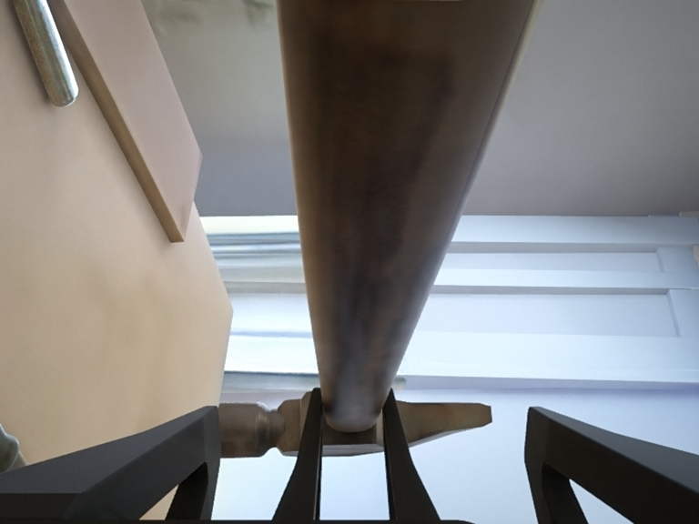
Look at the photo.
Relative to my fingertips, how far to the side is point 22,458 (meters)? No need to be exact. left: 0.25
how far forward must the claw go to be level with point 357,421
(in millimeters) 102
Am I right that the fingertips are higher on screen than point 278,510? Yes
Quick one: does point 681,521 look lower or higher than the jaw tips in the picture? Lower
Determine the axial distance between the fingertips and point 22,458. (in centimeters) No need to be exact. 31
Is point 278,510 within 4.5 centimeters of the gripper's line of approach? No
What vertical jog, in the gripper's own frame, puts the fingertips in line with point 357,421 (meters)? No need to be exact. down: 0.06
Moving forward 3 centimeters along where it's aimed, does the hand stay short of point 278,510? Yes
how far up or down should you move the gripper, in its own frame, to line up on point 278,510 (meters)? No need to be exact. down: 0.07
